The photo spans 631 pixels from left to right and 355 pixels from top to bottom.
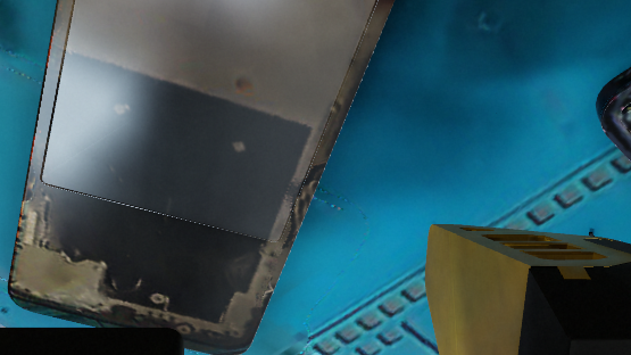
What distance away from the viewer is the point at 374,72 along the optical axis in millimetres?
226

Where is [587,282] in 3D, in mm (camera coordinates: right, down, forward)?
(35, 14, 130)

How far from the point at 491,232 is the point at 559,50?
0.209 feet

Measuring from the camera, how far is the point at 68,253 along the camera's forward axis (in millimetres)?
256

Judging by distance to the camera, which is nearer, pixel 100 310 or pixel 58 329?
pixel 58 329

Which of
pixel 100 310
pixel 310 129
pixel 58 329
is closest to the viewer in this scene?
pixel 58 329

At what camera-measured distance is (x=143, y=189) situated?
242 millimetres

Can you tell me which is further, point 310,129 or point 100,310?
point 100,310

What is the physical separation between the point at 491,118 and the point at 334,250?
57 millimetres

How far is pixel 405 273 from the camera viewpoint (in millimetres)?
267

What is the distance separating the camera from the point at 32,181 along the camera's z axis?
24.1 centimetres

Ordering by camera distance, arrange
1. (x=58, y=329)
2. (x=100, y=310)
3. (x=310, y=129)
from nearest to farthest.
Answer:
(x=58, y=329), (x=310, y=129), (x=100, y=310)

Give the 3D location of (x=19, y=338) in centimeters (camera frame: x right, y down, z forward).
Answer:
(-3.3, 1.8, 10.7)

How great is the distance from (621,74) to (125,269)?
134 millimetres

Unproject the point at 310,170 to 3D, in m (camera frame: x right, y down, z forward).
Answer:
(-0.001, -0.002, 0.237)

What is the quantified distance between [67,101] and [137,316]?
0.07 metres

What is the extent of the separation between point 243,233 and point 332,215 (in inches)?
0.93

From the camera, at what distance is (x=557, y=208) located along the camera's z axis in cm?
25.1

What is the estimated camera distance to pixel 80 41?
215mm

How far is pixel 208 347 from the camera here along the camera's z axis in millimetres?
278

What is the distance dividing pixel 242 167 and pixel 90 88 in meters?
0.04

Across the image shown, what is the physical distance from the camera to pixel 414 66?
8.87 inches
